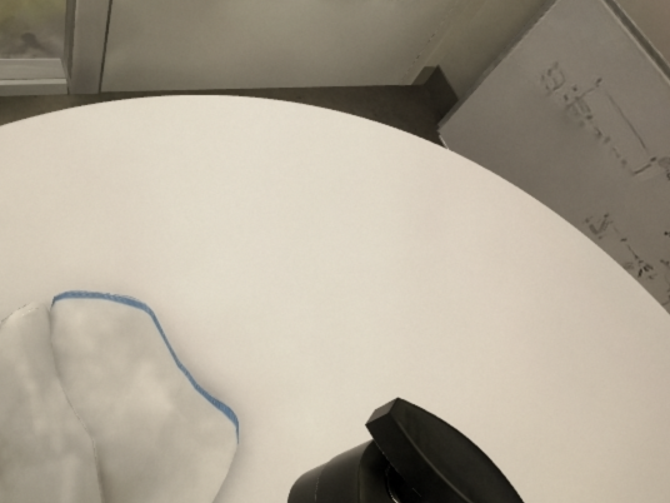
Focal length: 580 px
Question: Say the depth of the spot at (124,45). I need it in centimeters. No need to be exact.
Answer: Looks like 123 cm.

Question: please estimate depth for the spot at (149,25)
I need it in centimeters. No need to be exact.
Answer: About 122 cm from the camera.

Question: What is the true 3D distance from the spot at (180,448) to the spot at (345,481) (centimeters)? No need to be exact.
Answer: Estimated: 21 cm.

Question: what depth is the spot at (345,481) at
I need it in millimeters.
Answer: Depth: 136 mm.

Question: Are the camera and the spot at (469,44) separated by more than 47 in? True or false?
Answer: true

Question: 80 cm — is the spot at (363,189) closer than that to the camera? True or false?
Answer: true

